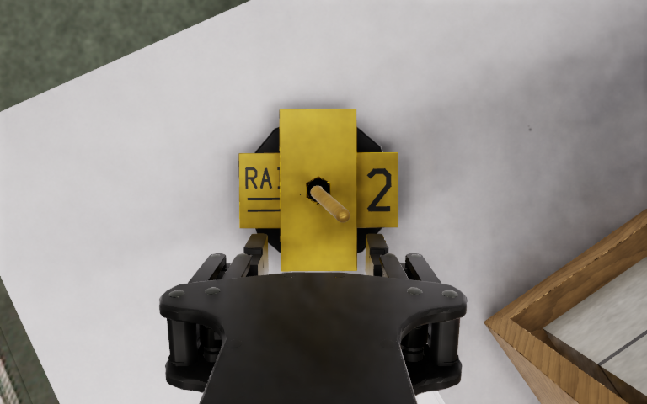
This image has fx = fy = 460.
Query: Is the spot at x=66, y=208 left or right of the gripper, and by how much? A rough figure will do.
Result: Left 13 centimeters
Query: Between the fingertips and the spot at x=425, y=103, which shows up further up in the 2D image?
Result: The spot at x=425, y=103
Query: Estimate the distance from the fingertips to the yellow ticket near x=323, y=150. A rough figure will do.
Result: 5 centimeters
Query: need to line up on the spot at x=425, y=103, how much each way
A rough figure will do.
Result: Right 5 centimeters, then up 6 centimeters
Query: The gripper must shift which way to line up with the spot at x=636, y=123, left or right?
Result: Right
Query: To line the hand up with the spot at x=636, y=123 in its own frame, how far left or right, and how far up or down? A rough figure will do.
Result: Right 16 centimeters, then up 6 centimeters
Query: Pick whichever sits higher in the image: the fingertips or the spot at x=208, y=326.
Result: The fingertips
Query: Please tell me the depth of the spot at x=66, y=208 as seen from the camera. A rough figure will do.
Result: 23 centimeters
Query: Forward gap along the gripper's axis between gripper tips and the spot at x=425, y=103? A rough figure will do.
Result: 4 centimeters
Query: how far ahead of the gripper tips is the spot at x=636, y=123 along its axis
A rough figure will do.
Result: 4 centimeters
